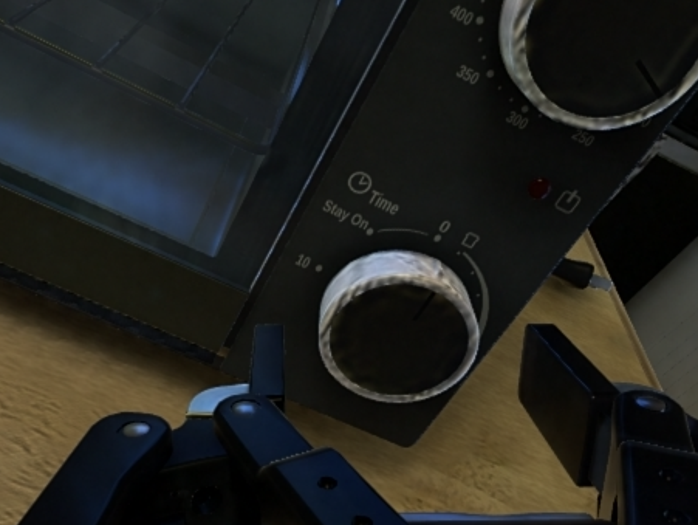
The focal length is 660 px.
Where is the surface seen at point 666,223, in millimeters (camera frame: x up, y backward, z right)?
(95, -1685, 775)

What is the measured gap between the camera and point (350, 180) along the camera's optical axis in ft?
0.563

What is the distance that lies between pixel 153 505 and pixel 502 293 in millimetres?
114

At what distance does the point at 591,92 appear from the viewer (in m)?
0.144

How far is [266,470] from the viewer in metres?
0.096

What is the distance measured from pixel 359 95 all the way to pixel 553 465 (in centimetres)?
19.5

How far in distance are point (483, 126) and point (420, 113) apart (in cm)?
1.6

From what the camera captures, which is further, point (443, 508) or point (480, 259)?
point (443, 508)

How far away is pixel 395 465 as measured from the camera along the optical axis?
0.241 m

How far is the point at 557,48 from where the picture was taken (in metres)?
0.140

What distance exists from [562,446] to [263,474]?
7.6cm

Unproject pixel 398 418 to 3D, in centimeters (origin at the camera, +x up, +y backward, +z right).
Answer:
(-4.9, -21.1, 1.5)

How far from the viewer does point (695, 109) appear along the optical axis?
1.509 meters

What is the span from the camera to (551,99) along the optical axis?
0.475 feet

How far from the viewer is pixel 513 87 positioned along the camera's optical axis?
0.160 metres
